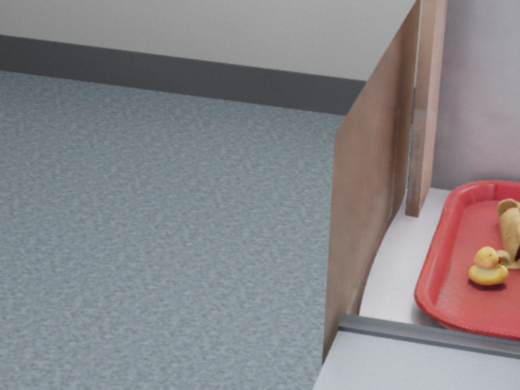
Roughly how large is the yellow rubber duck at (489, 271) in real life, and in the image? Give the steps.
True span ≈ 3.2 cm
Edges: (474, 256), (500, 282)
Span in pixels = √((500 - 474)² + (282 - 256)²) = 37 px
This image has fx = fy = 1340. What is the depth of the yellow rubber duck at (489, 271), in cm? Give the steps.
Distance = focal length × true span / span in pixels = 1340 × 3.2 / 37 = 115.9 cm
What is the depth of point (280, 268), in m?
2.744
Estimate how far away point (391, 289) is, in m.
1.157
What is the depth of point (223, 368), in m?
2.390
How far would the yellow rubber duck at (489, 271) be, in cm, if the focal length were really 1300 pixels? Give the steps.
Distance = focal length × true span / span in pixels = 1300 × 3.2 / 37 = 112.4 cm
